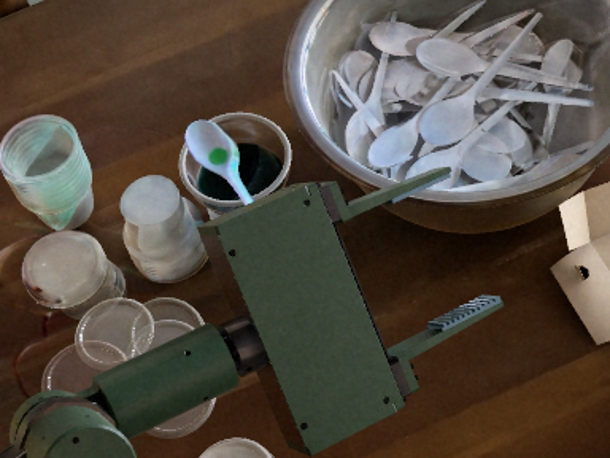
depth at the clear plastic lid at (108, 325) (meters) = 1.21
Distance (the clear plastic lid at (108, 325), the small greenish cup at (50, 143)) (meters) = 0.17
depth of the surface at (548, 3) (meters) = 1.26
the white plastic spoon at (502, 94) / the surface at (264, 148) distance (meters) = 0.21
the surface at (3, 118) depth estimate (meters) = 1.36
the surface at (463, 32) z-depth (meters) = 1.28
